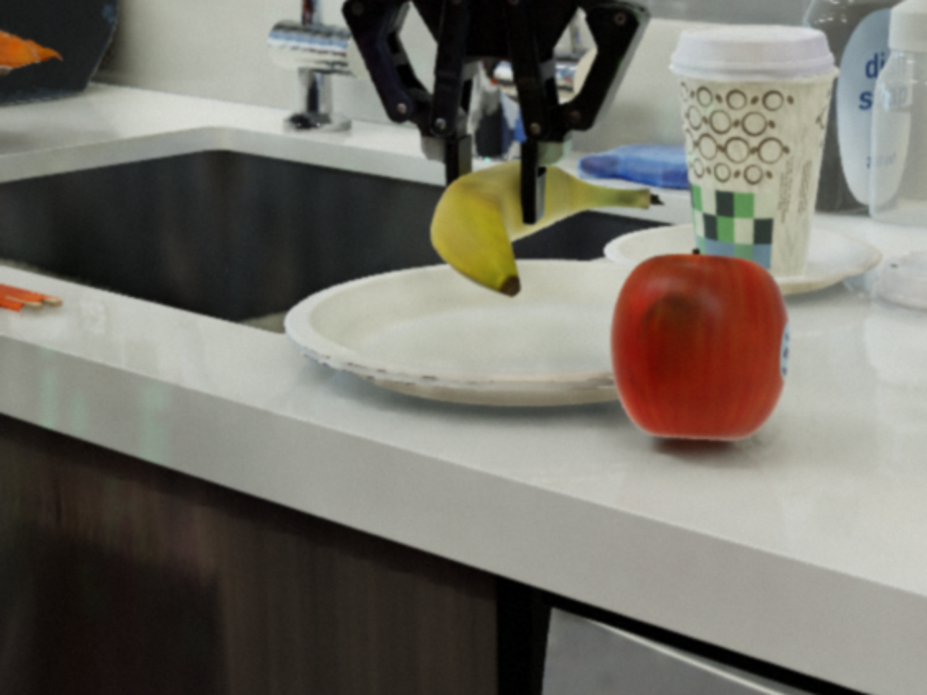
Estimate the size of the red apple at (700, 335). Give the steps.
Physical size ≈ 7.2 cm
Endpoints: (700, 252), (700, 439)
Apparent size = 439 - 252 = 187 px
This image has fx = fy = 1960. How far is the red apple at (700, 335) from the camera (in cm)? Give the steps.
Distance = focal length * physical size / apparent size = 1960 * 7.2 / 187 = 75.5 cm
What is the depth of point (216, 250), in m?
1.62
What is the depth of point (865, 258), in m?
1.06
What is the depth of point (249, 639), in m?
0.89
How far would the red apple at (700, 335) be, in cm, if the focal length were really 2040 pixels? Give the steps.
Distance = focal length * physical size / apparent size = 2040 * 7.2 / 187 = 78.5 cm
